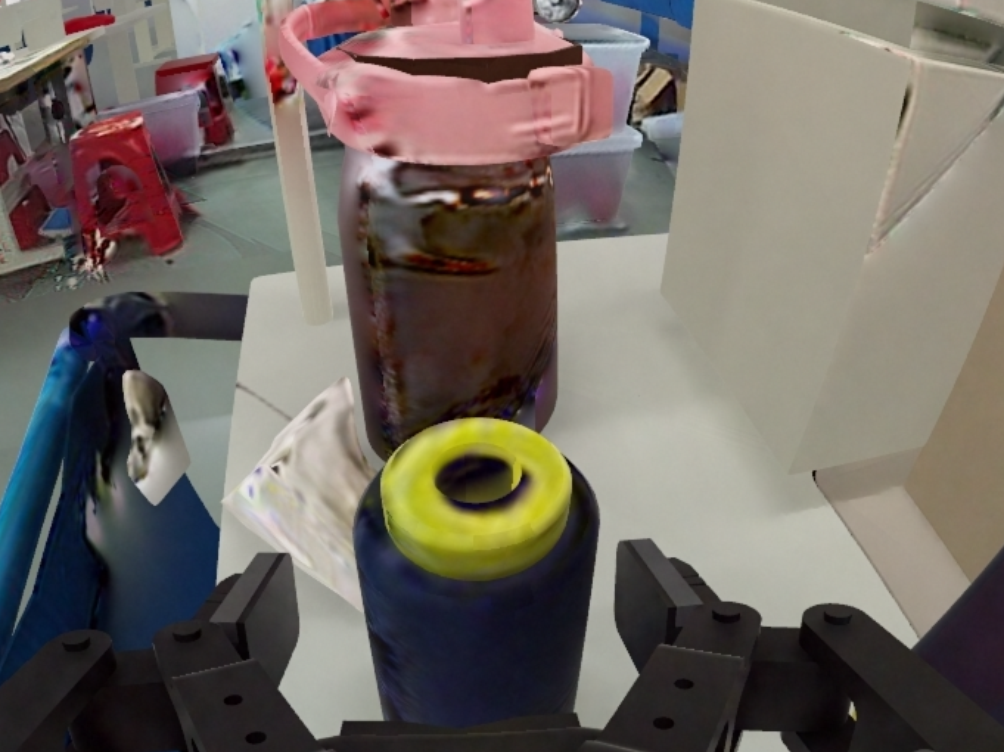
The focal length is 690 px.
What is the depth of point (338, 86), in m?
0.190
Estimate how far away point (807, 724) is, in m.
0.094
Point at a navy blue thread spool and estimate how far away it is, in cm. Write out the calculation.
Pixel: (443, 630)
Opposite edges: (359, 587), (595, 554)
Size in the image = √((595 − 359)² + (587 − 554)²) = 238 px
Actual size ≈ 4.4 cm
Depth = focal length × actual size / size in the image = 690 × 4.4 / 238 = 12.8 cm
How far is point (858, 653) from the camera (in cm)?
8.4
